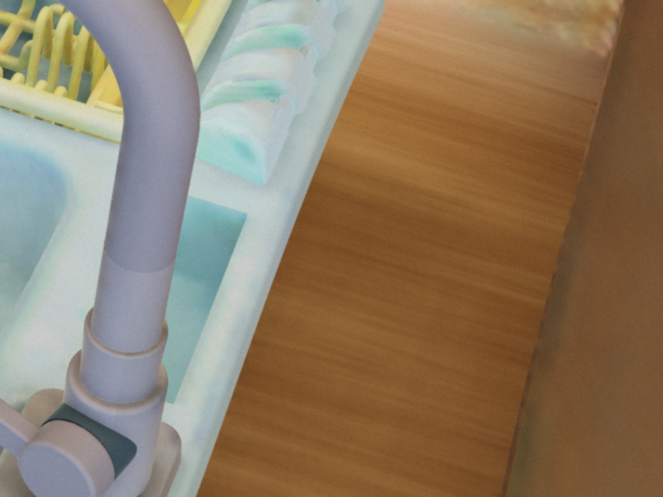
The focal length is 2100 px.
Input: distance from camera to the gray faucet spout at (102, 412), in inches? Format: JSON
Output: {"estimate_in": 22.4}
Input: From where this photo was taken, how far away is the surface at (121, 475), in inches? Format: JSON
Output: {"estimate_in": 23.2}
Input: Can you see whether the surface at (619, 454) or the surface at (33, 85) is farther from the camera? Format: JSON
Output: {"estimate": "surface at (33, 85)"}
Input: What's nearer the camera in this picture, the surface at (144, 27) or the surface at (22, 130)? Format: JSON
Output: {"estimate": "surface at (144, 27)"}
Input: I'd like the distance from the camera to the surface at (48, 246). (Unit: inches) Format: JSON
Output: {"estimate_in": 26.7}
